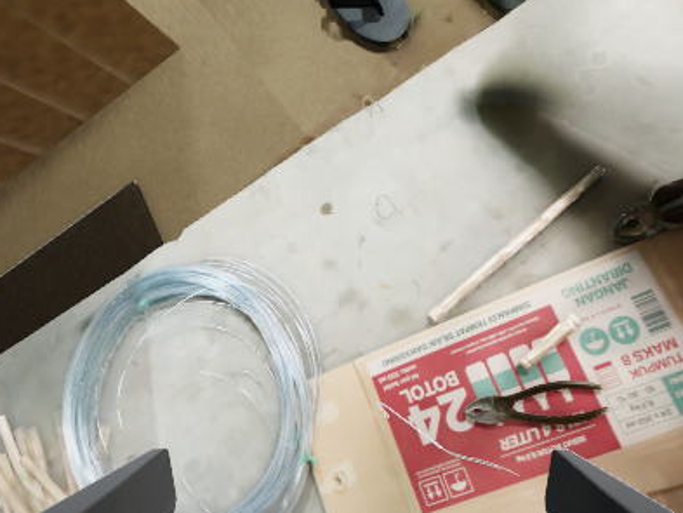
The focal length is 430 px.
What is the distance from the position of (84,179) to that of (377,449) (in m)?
0.863

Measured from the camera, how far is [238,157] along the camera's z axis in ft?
2.846

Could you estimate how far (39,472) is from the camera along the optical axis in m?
0.681

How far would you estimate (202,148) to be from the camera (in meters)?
0.898

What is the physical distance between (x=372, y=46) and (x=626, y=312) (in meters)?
0.625

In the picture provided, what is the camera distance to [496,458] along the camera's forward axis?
19.36 inches

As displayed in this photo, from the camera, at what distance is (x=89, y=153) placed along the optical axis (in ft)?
3.255

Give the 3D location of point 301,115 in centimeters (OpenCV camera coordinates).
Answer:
(-7.5, -27.0, 83.5)

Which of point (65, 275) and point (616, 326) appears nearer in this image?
point (616, 326)

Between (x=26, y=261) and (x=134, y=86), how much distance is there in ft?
1.490

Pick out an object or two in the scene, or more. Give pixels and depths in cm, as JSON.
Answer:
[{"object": "silver wire coil", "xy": [287, 484], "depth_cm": 55.9}, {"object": "sandal", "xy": [384, 4], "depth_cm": 78.5}, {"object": "long light wooden stick", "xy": [576, 190], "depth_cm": 49.6}]

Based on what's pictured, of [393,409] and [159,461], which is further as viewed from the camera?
[393,409]

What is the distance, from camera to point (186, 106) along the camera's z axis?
92.4 cm

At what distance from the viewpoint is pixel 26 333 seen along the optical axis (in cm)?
96.7

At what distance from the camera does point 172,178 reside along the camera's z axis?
91.2cm

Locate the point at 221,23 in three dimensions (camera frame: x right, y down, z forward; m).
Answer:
(-0.249, -0.488, 0.922)

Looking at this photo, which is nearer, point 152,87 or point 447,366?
point 447,366

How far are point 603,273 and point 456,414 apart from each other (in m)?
0.239
